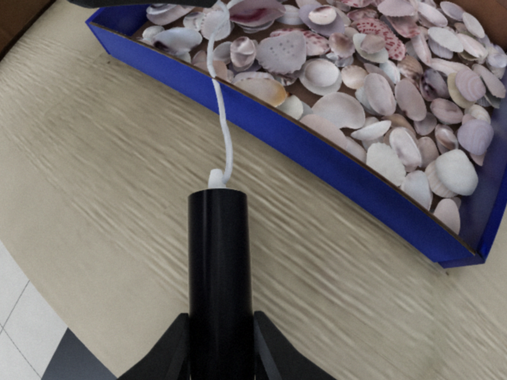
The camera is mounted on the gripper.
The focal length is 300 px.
the clam shell near 246,50 left-right relation to gripper	right
the light grey seashell near 281,56 left-right relation to gripper	right
the white clam shell near 181,40 left-right relation to gripper	left
the lilac clam shell near 480,139 left-right relation to gripper	right
the lilac clam shell near 480,139 distance along gripper axis	0.053 metres
gripper approach distance the clam shell near 246,50	0.114 metres
TCP approach offset of the white clam shell near 181,40	0.132 metres
